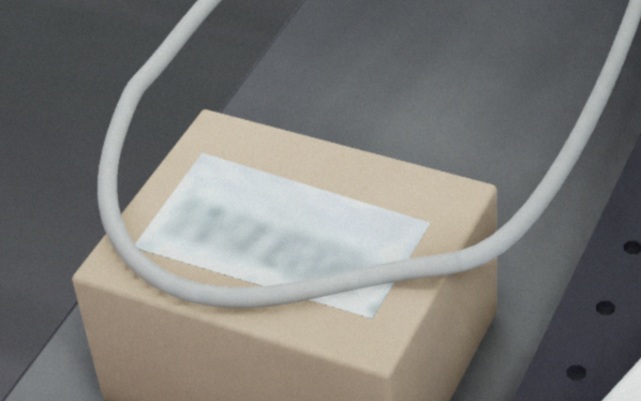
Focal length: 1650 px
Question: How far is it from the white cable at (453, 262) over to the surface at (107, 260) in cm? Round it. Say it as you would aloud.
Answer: nine centimetres

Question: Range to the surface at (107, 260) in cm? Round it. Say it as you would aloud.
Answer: forty-four centimetres

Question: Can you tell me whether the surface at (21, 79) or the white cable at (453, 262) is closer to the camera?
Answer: the white cable at (453, 262)

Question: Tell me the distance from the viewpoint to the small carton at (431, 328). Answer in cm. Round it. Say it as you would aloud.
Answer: forty-two centimetres

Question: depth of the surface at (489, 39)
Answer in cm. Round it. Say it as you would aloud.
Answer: fifty-seven centimetres

